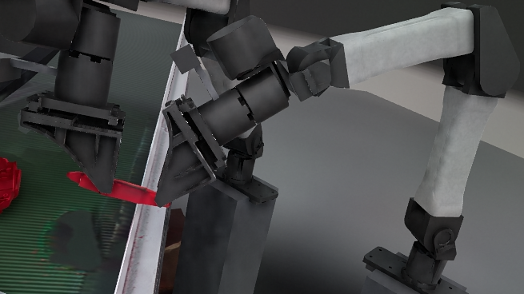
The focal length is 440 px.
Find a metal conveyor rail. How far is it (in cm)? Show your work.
Location: (148, 250)
Edge pixels: (126, 273), (155, 279)
Apparent size = √((155 − 126)² + (279 − 273)²) = 30 px
Physical size ≈ 3.8 cm
Distance = focal length × physical size ÷ apparent size = 440 × 3.8 ÷ 30 = 55.7 cm
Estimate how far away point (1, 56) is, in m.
0.468
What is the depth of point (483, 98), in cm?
61.9
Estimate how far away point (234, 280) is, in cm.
102.5
